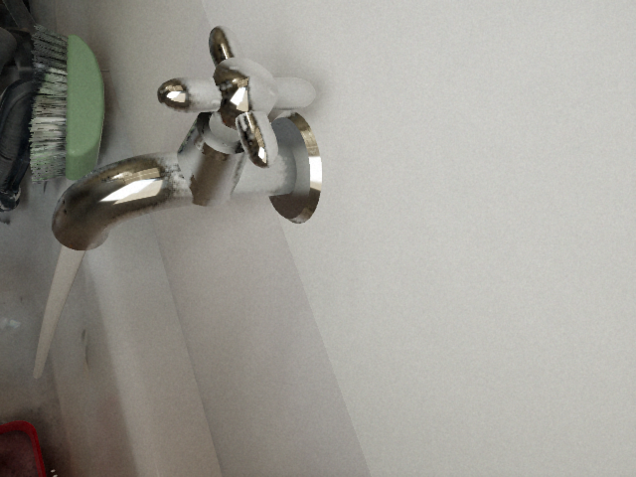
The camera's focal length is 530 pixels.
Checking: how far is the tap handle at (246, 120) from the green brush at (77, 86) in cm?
roughly 31.9cm
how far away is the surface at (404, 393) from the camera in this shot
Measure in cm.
17.9cm, roughly.
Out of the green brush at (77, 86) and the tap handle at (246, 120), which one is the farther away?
The more distant is the green brush.
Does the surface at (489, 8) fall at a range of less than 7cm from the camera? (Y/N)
N
